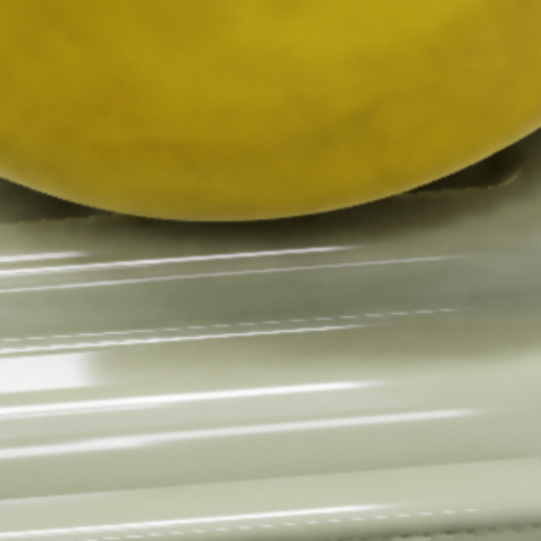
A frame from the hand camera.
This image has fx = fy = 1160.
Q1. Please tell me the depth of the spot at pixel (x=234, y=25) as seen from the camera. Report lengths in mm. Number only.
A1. 68

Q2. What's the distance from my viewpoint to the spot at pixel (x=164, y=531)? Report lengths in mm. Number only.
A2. 78

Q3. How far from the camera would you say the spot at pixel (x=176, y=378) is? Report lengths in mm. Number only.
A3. 83

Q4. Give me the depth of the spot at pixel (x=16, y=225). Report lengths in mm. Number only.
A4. 89

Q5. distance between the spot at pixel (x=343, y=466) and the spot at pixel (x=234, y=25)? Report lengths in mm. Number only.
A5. 31

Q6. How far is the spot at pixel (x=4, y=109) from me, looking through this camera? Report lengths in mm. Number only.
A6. 75

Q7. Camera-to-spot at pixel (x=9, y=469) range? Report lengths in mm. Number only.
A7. 80

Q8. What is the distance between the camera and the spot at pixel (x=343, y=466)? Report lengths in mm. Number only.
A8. 80

